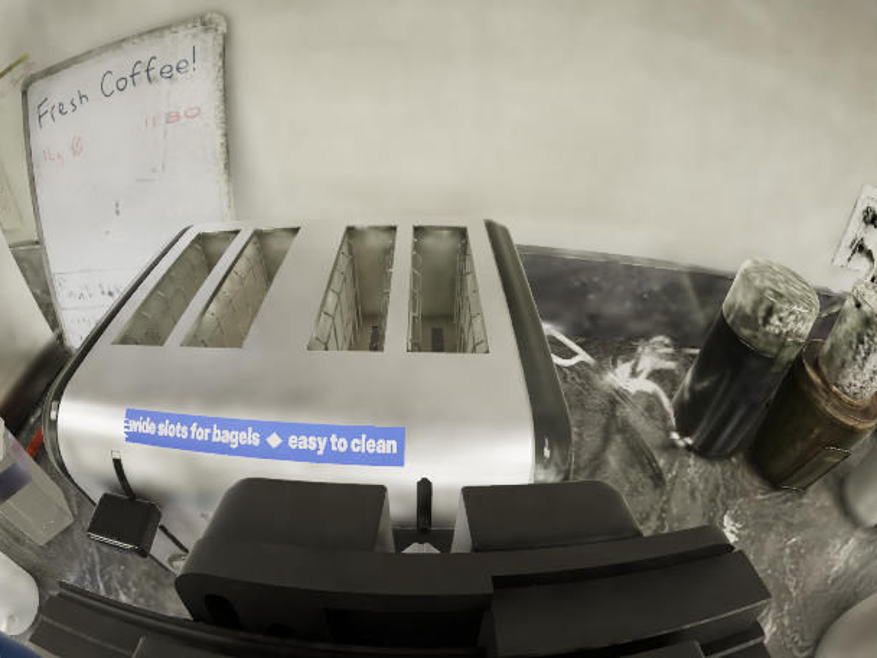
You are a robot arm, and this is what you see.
The end effector reaches pixel 432,106 with its fingertips after moving 0.8 centimeters right, 18.4 centimeters up and 30.5 centimeters forward.
Aiming the tool tip at the square salt mill without moving forward requires 32.0 centimeters left and 10.6 centimeters down.
For the tool tip to get to pixel 91,416, move it 15.4 centimeters left, 3.0 centimeters up and 3.0 centimeters forward.
The arm's lateral step to align the jaws with the black coffee grinder seen at 726,378 is 25.9 centimeters right.
